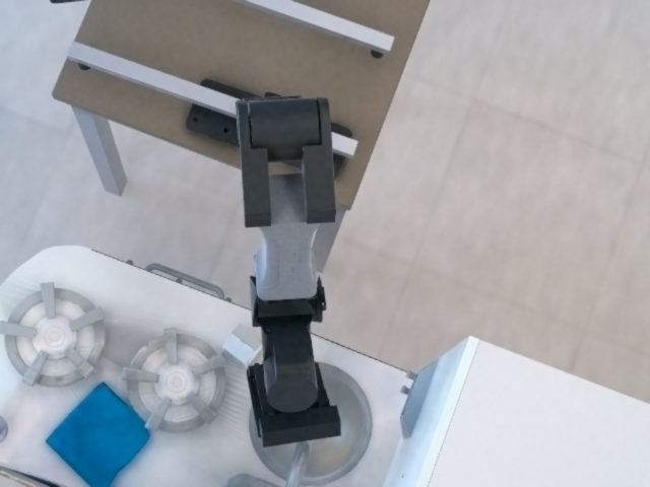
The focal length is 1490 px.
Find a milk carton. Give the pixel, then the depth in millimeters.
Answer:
(240, 343), 1887 millimeters

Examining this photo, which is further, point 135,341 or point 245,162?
point 135,341

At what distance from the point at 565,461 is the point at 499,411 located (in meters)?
0.088

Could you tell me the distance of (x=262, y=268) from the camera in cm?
160.9

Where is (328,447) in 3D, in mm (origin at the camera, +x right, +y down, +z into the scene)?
(5, 274, 2000)

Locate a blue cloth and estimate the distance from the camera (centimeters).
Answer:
(88, 431), 192.7 centimeters

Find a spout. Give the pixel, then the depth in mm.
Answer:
(300, 464), 1786 mm

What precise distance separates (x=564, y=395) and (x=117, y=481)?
24.88 inches

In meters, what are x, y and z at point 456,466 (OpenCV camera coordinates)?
(0.140, 0.237, 1.585)

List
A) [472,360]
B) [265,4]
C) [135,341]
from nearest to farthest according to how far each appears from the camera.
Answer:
[472,360] < [265,4] < [135,341]

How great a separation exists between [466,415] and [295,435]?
0.214m

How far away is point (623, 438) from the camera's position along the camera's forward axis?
1601 millimetres

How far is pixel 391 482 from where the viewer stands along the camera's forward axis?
6.067 feet

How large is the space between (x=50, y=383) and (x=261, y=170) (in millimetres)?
615

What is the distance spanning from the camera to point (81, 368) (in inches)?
75.73

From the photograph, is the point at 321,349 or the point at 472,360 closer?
the point at 472,360

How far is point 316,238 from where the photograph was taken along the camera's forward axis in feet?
7.319

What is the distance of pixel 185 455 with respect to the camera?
1938mm

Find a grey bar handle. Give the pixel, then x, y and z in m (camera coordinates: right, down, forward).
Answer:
[166,271], at (-0.225, 0.040, 2.113)

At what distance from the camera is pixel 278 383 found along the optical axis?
1644 millimetres

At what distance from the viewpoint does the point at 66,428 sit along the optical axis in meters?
1.927
